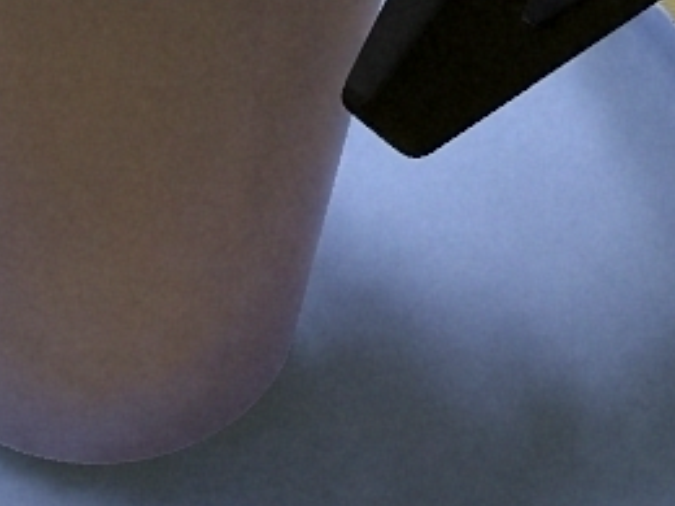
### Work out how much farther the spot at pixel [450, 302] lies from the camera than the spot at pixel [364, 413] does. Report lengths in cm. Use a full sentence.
Relative to the spot at pixel [364, 413], the spot at pixel [450, 302] is further back by 2.6 cm.

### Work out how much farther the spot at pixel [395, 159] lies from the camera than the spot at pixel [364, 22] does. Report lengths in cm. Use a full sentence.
Relative to the spot at pixel [364, 22], the spot at pixel [395, 159] is further back by 11.9 cm.

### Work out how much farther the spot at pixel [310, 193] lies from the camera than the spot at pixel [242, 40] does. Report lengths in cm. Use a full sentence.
Relative to the spot at pixel [242, 40], the spot at pixel [310, 193] is further back by 3.3 cm.

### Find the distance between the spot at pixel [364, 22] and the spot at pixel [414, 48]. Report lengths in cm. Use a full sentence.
The spot at pixel [414, 48] lies at a distance from the spot at pixel [364, 22] of about 4.8 cm.

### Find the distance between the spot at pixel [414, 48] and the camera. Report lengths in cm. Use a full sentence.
The spot at pixel [414, 48] has a depth from the camera of 6.7 cm.

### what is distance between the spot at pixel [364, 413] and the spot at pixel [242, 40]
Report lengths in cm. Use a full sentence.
The distance separating the spot at pixel [364, 413] and the spot at pixel [242, 40] is roughly 9.4 cm.

